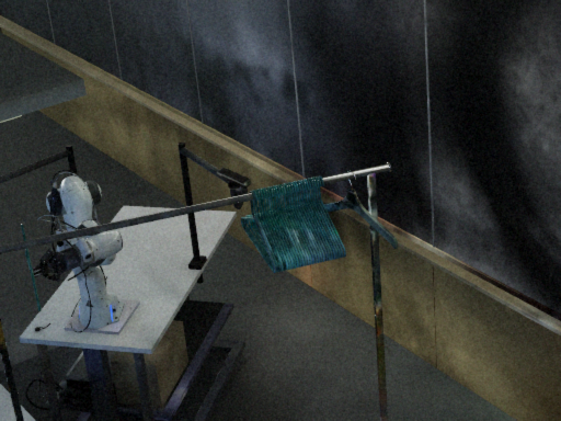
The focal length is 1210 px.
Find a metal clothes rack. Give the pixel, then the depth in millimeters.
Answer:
(239, 200), 4171 millimeters

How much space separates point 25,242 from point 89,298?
896mm

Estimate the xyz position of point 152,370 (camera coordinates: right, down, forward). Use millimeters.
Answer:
(-546, 682, 5166)

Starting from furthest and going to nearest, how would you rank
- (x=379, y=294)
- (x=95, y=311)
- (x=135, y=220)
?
(x=95, y=311)
(x=379, y=294)
(x=135, y=220)

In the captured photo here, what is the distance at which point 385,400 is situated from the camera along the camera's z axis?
4.74 metres

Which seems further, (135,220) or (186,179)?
(186,179)

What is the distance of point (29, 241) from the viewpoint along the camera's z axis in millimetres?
4015

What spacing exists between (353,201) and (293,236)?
0.910ft

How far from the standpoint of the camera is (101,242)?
168.99 inches

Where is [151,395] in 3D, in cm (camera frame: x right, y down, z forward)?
(-55.8, 80.0, 523.5)

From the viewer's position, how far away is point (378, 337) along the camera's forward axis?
4.60 metres

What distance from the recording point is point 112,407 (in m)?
5.23

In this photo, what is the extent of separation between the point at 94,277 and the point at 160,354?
1.570 ft

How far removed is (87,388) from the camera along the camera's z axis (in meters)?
5.39

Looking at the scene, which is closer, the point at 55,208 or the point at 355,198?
the point at 355,198

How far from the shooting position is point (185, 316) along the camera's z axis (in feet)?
19.38

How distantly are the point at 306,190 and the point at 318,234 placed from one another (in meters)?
0.18

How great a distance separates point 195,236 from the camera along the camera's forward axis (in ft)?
17.82
